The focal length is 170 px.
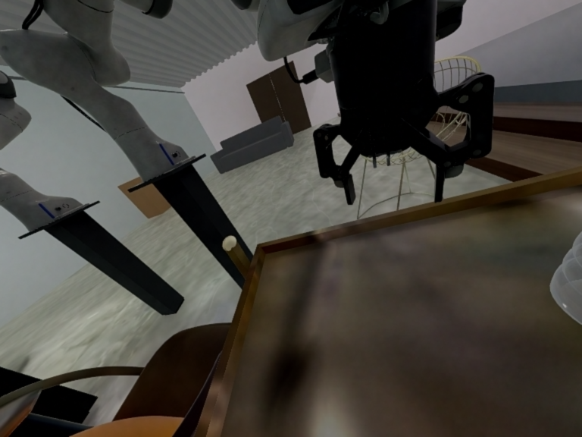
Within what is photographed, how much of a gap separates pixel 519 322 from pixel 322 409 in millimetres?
148

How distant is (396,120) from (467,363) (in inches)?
7.29

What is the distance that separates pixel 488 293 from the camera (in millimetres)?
138

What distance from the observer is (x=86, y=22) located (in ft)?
1.268

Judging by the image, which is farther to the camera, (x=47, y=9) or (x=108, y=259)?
(x=108, y=259)

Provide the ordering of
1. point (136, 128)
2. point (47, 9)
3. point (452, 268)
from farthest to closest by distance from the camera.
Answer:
point (136, 128), point (47, 9), point (452, 268)

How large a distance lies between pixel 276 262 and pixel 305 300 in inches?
3.11

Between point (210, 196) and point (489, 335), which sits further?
point (210, 196)

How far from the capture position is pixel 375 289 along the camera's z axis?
173 millimetres

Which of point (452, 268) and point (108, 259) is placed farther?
point (108, 259)

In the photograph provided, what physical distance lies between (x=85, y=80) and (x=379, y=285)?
0.811m

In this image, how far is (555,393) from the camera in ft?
0.307

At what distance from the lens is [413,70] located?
12.3cm

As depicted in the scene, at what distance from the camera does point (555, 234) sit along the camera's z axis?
0.154m

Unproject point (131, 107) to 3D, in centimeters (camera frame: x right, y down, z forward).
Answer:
(-49.5, -34.5, 54.1)

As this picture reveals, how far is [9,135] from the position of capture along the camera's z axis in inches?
29.19

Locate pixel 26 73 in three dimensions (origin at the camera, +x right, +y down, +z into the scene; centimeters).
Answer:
(-61.7, -33.6, 40.5)

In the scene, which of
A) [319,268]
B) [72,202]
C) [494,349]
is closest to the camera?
[494,349]

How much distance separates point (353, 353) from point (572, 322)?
0.456ft

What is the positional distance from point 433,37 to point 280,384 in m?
0.281

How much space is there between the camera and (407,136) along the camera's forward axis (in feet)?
0.509

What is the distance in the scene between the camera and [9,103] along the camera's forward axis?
0.754 meters

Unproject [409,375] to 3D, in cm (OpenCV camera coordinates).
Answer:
(8.1, 10.6, 11.8)
